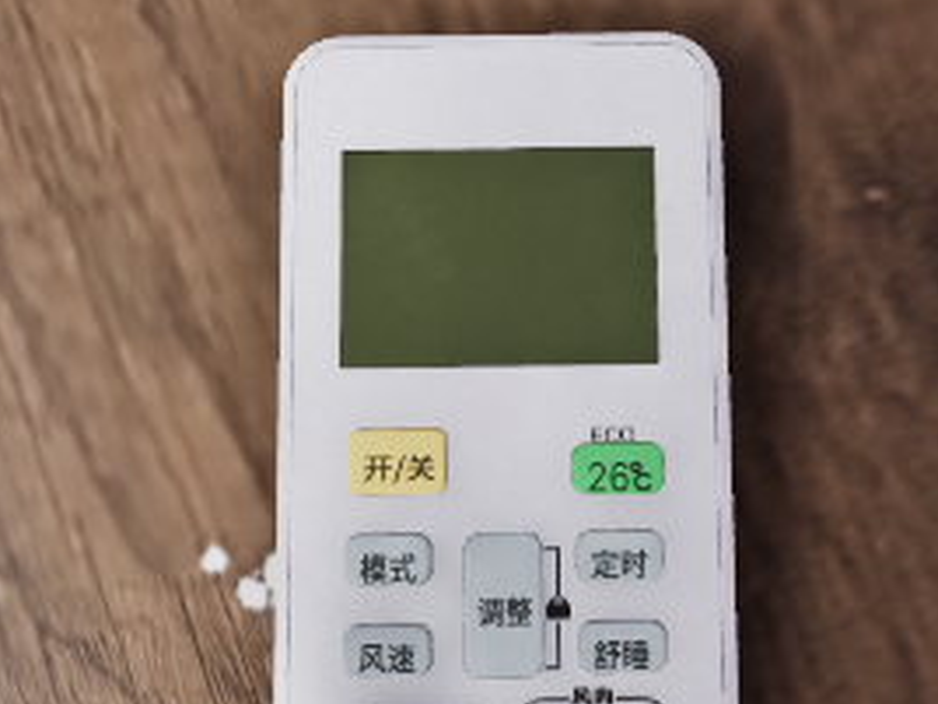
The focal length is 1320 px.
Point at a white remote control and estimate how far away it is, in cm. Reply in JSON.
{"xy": [568, 544], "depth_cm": 15.4}
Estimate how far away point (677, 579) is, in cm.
15.3
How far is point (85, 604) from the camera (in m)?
0.170
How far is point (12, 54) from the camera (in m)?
0.179
